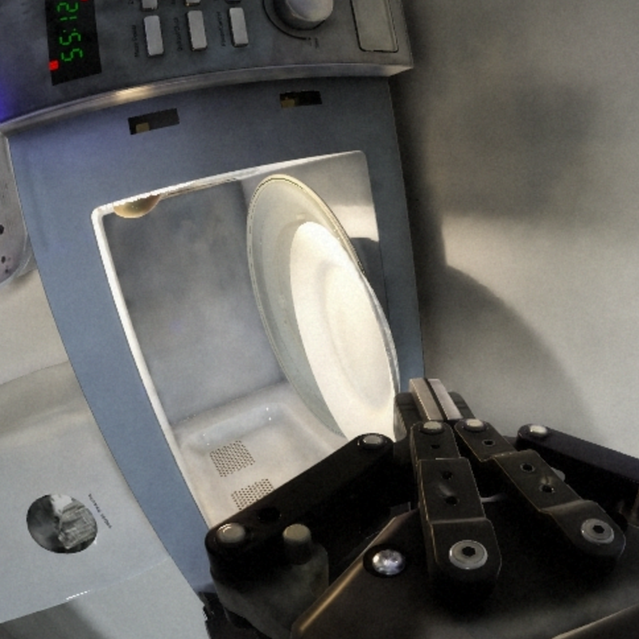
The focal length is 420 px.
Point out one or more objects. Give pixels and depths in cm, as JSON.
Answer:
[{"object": "white plate", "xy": [321, 284], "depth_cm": 35.6}]

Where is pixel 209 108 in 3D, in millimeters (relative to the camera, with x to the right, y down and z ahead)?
(-62, -117, 211)

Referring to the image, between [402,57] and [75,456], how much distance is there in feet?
1.423

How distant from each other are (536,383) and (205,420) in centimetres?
40.9

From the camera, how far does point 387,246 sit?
288 mm

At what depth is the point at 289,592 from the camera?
0.225 feet

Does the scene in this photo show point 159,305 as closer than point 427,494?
No

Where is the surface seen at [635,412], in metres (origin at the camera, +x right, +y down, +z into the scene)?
(0.172, 0.049, 0.182)

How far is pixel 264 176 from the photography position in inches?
16.75

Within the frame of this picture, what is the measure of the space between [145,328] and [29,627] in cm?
56.9

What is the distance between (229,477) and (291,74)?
390 millimetres

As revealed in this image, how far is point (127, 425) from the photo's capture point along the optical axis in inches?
9.01

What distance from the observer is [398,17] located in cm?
22.0

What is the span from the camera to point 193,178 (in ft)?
0.714

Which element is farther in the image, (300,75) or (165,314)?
(165,314)

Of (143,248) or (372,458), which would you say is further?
(143,248)

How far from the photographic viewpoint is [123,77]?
0.537 feet

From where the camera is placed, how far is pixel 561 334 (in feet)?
0.717
